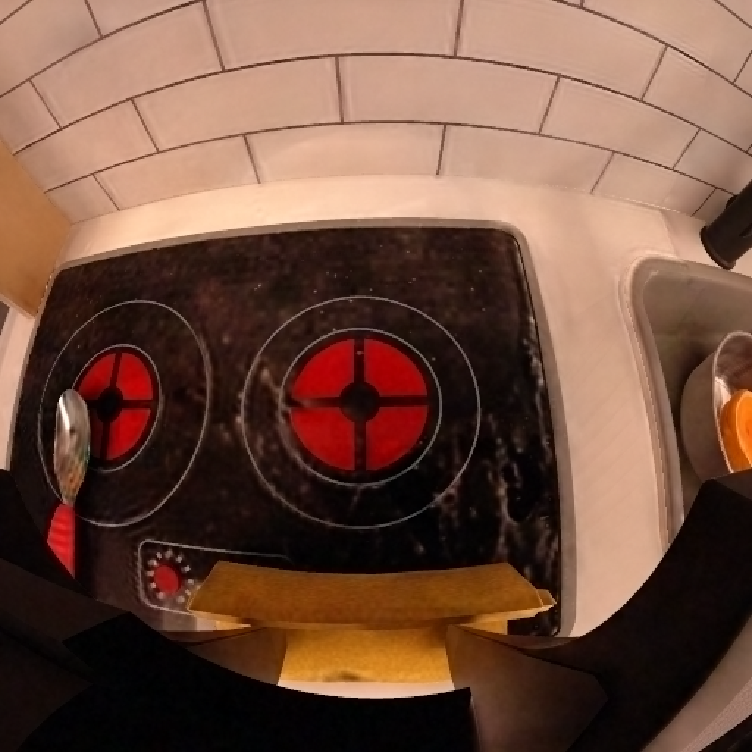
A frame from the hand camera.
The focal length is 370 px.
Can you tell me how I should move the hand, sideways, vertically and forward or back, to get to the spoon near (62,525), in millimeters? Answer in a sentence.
My fingers reach the spoon near (62,525) once I move 130 mm to the left, 25 mm up and 8 mm forward.
